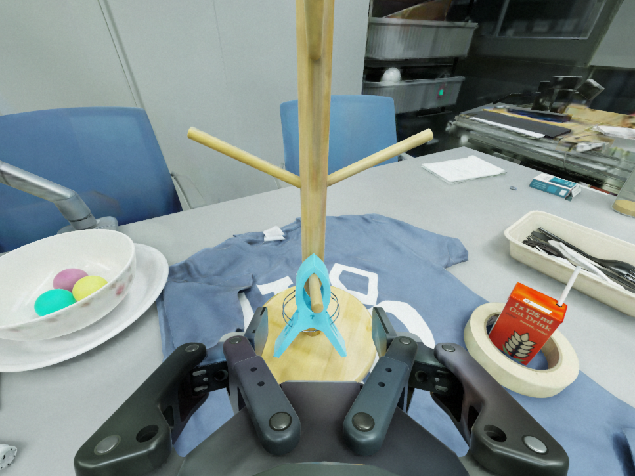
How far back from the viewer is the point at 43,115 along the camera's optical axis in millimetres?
757

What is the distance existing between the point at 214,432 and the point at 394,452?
0.06 m

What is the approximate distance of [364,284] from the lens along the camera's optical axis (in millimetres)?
428

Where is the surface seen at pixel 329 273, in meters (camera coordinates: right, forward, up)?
(0.021, 0.448, -0.060)

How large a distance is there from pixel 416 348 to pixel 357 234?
42.1cm

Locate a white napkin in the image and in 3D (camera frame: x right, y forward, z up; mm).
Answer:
(452, 173), at (393, 783, 186)

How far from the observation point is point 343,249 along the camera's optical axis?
1.637ft

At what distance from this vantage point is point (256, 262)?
46.9cm

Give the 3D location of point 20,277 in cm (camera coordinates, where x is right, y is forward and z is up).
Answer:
(-41.0, 37.4, -5.5)

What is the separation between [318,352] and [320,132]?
0.813ft

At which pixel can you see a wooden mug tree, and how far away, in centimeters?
[312,46], 14.7 centimeters

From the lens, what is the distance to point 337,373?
0.987 ft

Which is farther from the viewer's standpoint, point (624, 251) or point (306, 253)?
point (624, 251)

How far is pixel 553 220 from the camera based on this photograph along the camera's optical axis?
51.5cm

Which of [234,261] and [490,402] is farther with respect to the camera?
[234,261]

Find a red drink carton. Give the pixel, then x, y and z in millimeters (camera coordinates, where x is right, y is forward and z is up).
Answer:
(530, 321), at (237, 297, -93)

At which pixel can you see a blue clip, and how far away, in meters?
(329,329), 0.274 meters

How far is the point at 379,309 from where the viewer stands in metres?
0.17

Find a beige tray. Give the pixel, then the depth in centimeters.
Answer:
(518,232), 49.7 centimeters

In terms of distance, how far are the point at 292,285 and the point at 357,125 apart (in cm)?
81.5

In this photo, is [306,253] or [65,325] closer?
[306,253]

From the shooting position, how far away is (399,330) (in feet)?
1.18
